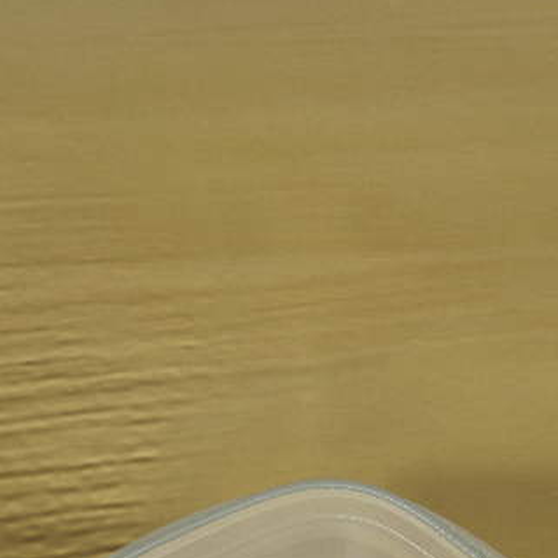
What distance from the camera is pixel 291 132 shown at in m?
0.28

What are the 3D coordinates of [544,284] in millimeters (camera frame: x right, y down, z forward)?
(105, 2, 200)

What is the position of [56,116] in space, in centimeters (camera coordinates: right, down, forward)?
(-10.7, -7.8, 30.8)

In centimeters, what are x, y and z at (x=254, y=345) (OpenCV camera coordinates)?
(-0.7, 2.5, 19.8)

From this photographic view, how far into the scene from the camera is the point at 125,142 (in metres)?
0.29

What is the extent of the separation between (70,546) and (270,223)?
14.0 centimetres

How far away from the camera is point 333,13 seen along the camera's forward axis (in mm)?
357

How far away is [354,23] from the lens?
0.35m

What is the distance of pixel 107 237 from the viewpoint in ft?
0.80

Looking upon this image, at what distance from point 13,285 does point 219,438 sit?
0.362ft

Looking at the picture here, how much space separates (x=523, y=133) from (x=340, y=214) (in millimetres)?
106

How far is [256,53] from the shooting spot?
13.09 inches

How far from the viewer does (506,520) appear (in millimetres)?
145

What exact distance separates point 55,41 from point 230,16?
0.10 metres

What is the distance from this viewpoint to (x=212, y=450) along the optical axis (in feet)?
0.57

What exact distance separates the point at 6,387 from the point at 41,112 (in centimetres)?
16.5

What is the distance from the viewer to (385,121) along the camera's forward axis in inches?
10.98

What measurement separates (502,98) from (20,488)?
274mm
